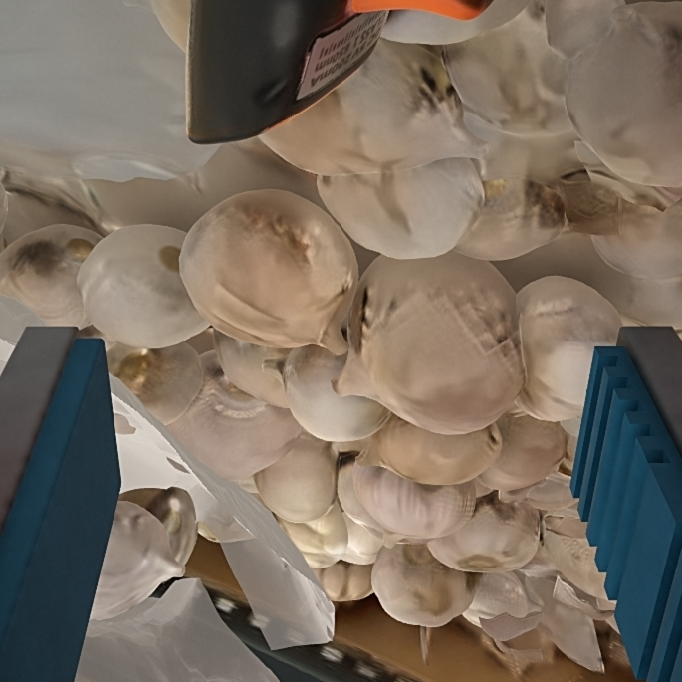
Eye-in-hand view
> What distance separates the surface at [196, 218] from the camera (centimetres)? Return JSON.
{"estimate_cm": 40.3}
> Which is the far one, the surface at [288, 253] or the surface at [365, 513]? Return JSON.
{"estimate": "surface at [365, 513]"}
> Distance of the surface at [66, 568] from the lens (centimetres)? Return JSON.
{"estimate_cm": 9.2}
> Tell me the depth offset from the surface at [646, 493] to the surface at [653, 115]. I need it in centimetres. Return JSON.
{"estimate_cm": 17.0}
